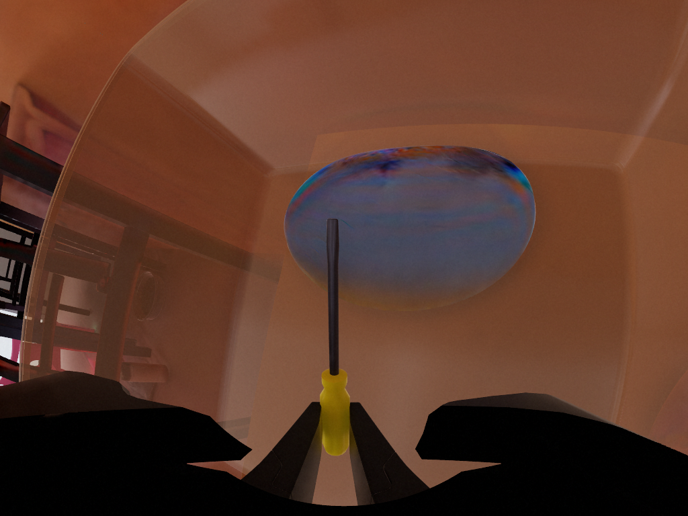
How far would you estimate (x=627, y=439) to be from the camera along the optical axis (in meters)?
0.011

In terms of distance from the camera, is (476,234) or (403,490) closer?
(403,490)

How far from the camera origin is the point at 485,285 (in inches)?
5.69

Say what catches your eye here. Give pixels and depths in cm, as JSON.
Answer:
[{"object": "yellow handled screwdriver", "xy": [339, 414], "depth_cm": 10.5}]

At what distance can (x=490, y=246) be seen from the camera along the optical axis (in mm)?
140

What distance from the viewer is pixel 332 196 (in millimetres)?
183

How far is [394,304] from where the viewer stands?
0.161 metres

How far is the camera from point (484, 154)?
152 millimetres

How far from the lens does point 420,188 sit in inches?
6.25

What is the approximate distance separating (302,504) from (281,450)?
0.083 m

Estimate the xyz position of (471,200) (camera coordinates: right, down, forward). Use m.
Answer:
(0.064, -0.029, 0.146)

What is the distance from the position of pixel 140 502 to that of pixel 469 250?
151 millimetres

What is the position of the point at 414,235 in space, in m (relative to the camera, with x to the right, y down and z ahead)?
(0.035, -0.011, 0.155)

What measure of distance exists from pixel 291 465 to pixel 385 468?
1.03 inches

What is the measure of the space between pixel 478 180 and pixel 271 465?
0.152 m

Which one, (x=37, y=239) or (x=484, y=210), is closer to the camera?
(x=484, y=210)

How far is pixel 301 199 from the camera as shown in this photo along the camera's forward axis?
7.76 inches

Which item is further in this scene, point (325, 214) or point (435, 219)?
point (325, 214)
